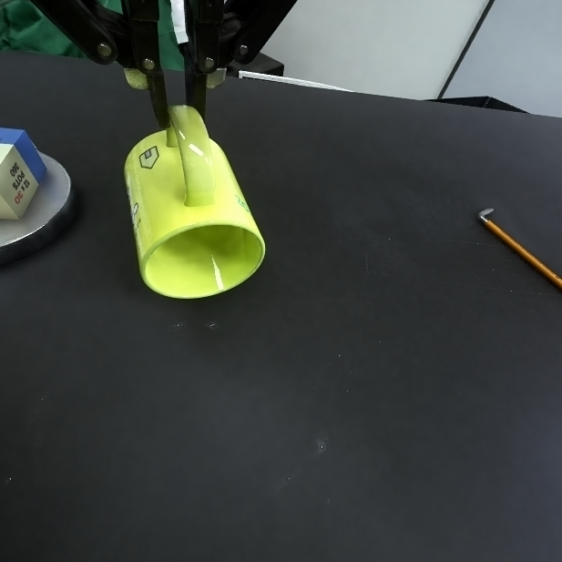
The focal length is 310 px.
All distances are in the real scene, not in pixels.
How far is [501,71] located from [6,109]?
126.2cm

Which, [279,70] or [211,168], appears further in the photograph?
[279,70]

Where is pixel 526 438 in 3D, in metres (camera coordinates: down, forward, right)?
(0.130, 0.248, 0.202)

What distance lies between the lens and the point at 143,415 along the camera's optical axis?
0.717 ft

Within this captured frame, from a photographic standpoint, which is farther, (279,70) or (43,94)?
(279,70)

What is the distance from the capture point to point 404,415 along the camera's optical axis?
245mm

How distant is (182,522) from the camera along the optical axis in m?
0.19

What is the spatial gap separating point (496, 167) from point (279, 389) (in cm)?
50.7

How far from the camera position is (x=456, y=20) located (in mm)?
951

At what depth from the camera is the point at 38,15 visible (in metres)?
0.47

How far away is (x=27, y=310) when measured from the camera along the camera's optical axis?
25.0cm

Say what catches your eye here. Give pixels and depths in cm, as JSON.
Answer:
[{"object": "yellow green mug", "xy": [175, 167], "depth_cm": 20.1}, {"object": "silver metal plate", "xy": [36, 225], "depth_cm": 27.3}]

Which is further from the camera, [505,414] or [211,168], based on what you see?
[505,414]

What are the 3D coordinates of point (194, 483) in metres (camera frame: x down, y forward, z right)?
(0.133, 0.200, -0.057)

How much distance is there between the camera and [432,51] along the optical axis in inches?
40.63

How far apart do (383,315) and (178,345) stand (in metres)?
0.19

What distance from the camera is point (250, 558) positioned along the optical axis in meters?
0.18

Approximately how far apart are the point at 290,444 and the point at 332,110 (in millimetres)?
508
